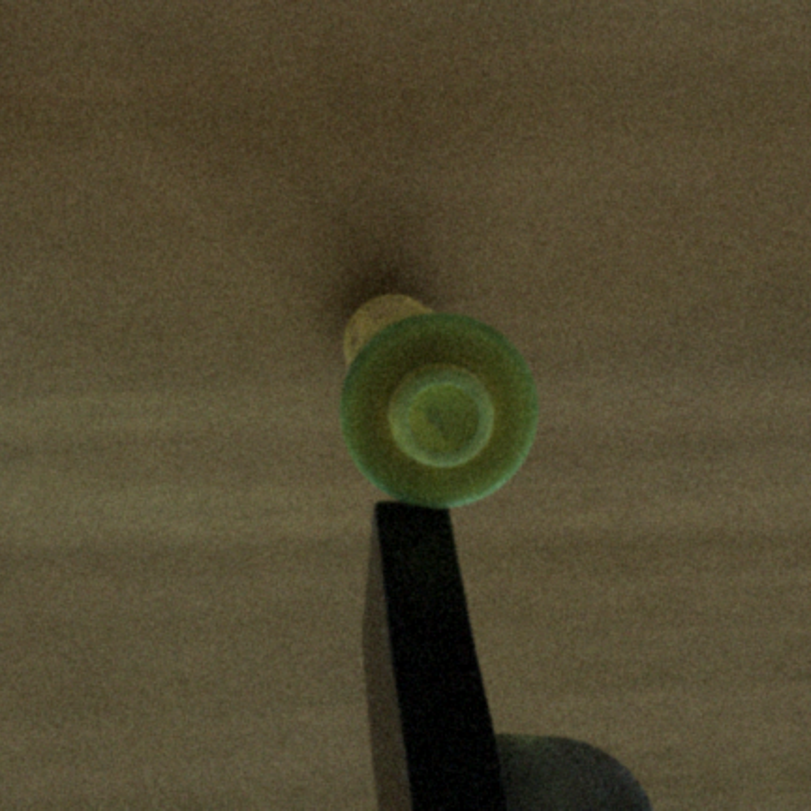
(1) Tell me whether the jaws would still fall short of pixel 496,716 once pushed 0.1 meters along their axis.
a) No b) Yes
Solution: a
(2) left or right of the jaws: pixel 808,573
a) left b) right
Solution: b
(3) Sideways, where's pixel 496,716 compared to the fingertips?
a) 0.060 meters right b) 0.060 meters left
Solution: a
(4) If we only count the gripper's forward direction, how far is pixel 808,573 from the fingertips?
a) 0.122 meters b) 0.181 meters c) 0.056 meters d) 0.083 meters
Solution: d
